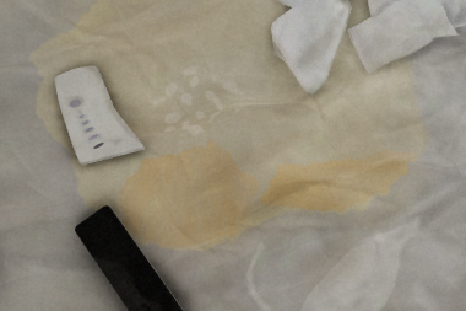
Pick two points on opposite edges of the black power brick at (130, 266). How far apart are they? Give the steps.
Physical size: about 4.6 cm
Edge pixels: (109, 282), (145, 256)
Size in the image = sqrt((145 - 109)^2 + (282 - 256)^2) = 44 px
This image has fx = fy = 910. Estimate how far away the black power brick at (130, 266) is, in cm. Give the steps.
Depth = focal length * physical size / size in the image = 910 * 4.6 / 44 = 95.1 cm
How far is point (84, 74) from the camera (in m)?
1.05
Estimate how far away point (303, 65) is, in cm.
106.1
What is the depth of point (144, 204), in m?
1.02
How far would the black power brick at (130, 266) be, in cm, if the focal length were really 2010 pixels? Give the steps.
Depth = focal length * physical size / size in the image = 2010 * 4.6 / 44 = 210.1 cm
